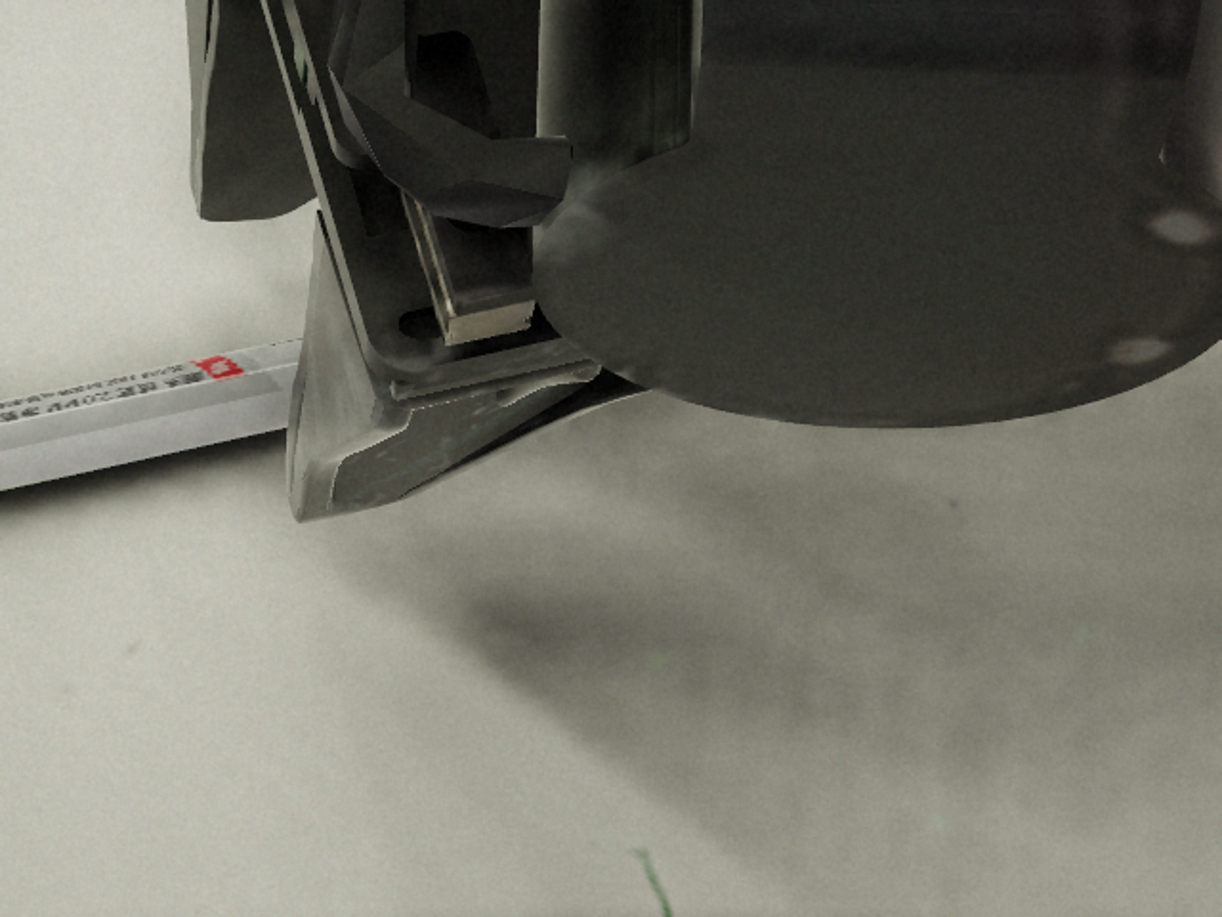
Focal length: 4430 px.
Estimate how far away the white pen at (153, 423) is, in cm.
51.5
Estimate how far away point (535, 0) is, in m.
0.448
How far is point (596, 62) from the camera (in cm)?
33.9
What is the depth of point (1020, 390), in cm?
36.7
